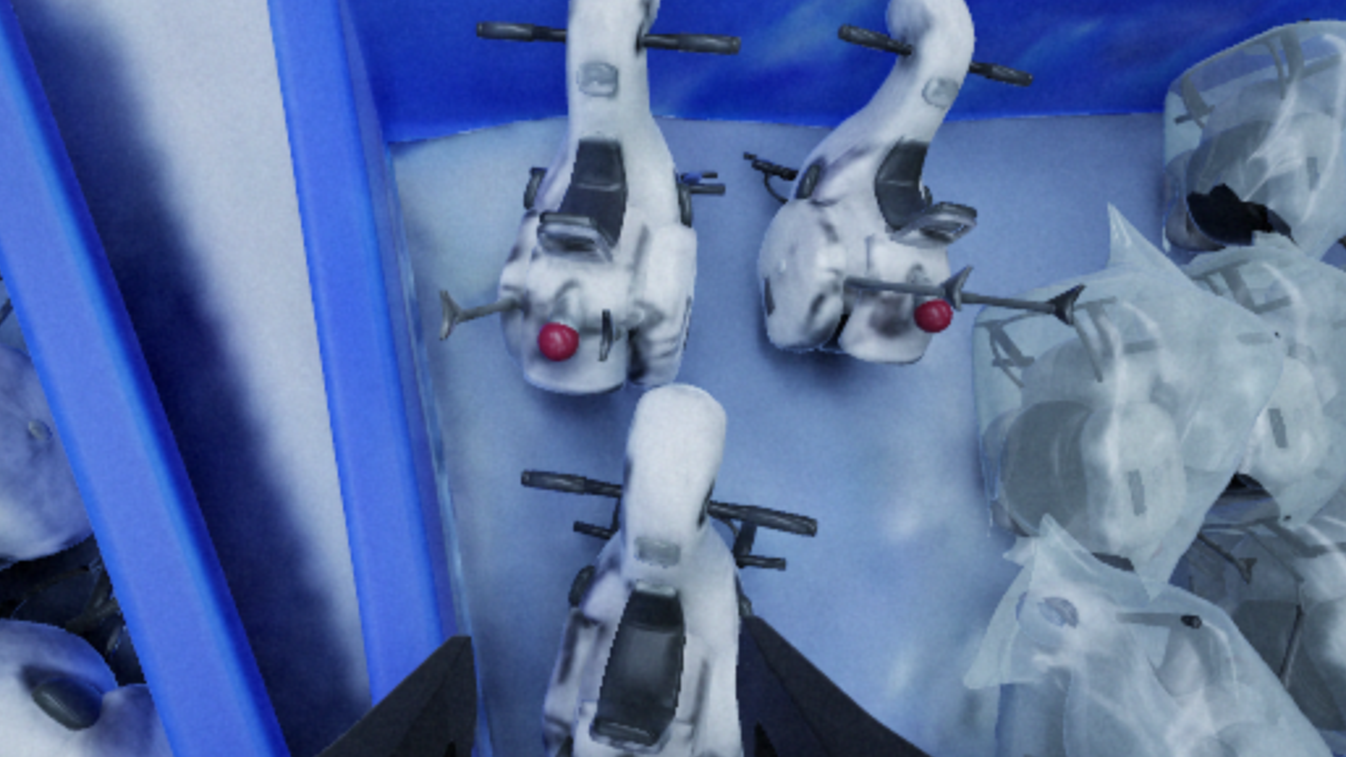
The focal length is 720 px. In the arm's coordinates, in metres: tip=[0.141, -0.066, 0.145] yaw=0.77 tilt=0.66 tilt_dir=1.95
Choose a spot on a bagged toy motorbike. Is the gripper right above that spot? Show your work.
Bagged toy motorbike: pixel (1281, 121)
Where the gripper would land: (492, 597)
Error right in the image ≈ 0.331 m
Error up in the image ≈ 0.199 m
Image right, in the arm's axes = (cos(yaw), sin(yaw)) = (cos(0.77), sin(0.77)) = (0.718, 0.696)
Image up, in the arm's axes = (-sin(yaw), cos(yaw)) = (-0.696, 0.718)
Move = error right × image right + error up × image up = 0.331 × (0.718, 0.696) + 0.199 × (-0.696, 0.718) = (0.099, 0.373) m
Target = tip + move = (0.141, -0.066) + (0.099, 0.373) = (0.240, 0.307) m
Distance to move = √(0.099² + 0.373²) = 0.386 m
Lined up (within 0.02 m)? 0.386 ≥ 0.02, so no
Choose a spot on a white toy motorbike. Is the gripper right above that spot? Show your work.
White toy motorbike: pixel (619, 252)
Where the gripper would land: (492, 597)
Error right in the image ≈ 0.026 m
Error up in the image ≈ 0.102 m
Image right, in the arm's axes = (cos(yaw), sin(yaw)) = (cos(0.77), sin(0.77)) = (0.718, 0.696)
Image up, in the arm's axes = (-sin(yaw), cos(yaw)) = (-0.696, 0.718)
Move = error right × image right + error up × image up = 0.026 × (0.718, 0.696) + 0.102 × (-0.696, 0.718) = (-0.052, 0.091) m
Target = tip + move = (0.141, -0.066) + (-0.052, 0.091) = (0.089, 0.025) m
Distance to move = √((-0.052)² + 0.091²) = 0.105 m
Lined up (within 0.02 m)? 0.105 ≥ 0.02, so no
